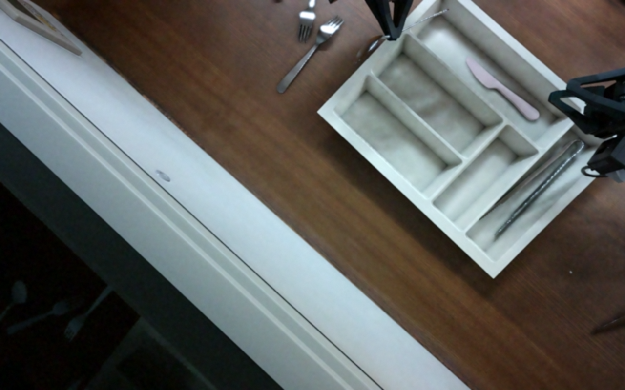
Has the pale pink plastic knife at 532,114 got more than 45 centimetres of space between it and the camera?
yes
Has the silver fork at 325,29 got more than 35 centimetres of space between it and the camera?
yes
Has pixel 517,337 got more than 200 centimetres of space between it and the camera?
no
Has pixel 44,182 got more than 20 centimetres of space between it and the camera?
yes
Has pixel 396,264 got more than 30 centimetres of space between it and the camera?
yes
Has pixel 540,160 got more than 50 centimetres of space between it and the camera?
yes
camera to pixel 566,208 distance pls
67.5 centimetres
